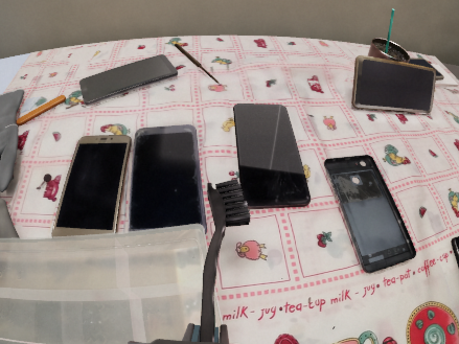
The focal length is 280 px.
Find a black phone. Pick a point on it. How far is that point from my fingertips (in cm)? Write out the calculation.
Where the fingertips would meet: at (207, 339), depth ≈ 13.7 cm
Black phone: at (262, 178), depth ≈ 30.9 cm
Forward = object depth - fingertip depth = 30.9 - 13.7 = 17.2 cm
Right of the fingertips ≈ 5.1 cm
Down from the fingertips ≈ -7.6 cm
Distance = sqrt(forward^2 + right^2 + down^2) = sqrt(17.2^2 + 5.1^2 + (-7.6)^2) = 19.5 cm
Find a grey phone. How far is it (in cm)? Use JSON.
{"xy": [155, 74], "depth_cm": 42.8}
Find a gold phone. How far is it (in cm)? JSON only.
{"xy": [78, 203], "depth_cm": 26.9}
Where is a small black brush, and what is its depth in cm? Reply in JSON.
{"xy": [229, 198], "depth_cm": 20.7}
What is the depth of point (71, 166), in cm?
30.0
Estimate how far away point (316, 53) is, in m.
0.507
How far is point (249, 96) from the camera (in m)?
0.410
